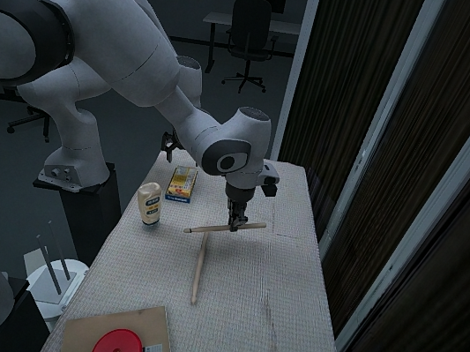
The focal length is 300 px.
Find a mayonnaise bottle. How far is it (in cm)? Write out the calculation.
Position in the image: (151, 214)
Opposite edges: (149, 182), (149, 224)
Size in pixels = 224 - 182 = 42 px
Real size ≈ 12.5 cm
Distance = focal length · real size / size in pixels = 300 · 12.5 / 42 = 89.3 cm
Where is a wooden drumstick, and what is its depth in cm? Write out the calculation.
Position in the image: (197, 229)
Opposite edges: (183, 230), (229, 227)
Size in pixels = √((229 - 183)² + (230 - 227)²) = 46 px
Real size ≈ 12.5 cm
Distance = focal length · real size / size in pixels = 300 · 12.5 / 46 = 81.5 cm
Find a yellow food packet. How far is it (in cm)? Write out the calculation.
Position in the image: (182, 173)
Opposite edges: (172, 177), (192, 184)
Size in pixels = √((192 - 172)² + (184 - 177)²) = 21 px
Real size ≈ 7.7 cm
Distance = focal length · real size / size in pixels = 300 · 7.7 / 21 = 110.0 cm
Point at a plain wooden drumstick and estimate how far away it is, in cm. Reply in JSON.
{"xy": [198, 265], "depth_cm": 78.3}
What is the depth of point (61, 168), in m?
0.951
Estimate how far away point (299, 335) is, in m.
0.679
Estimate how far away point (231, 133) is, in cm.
59.4
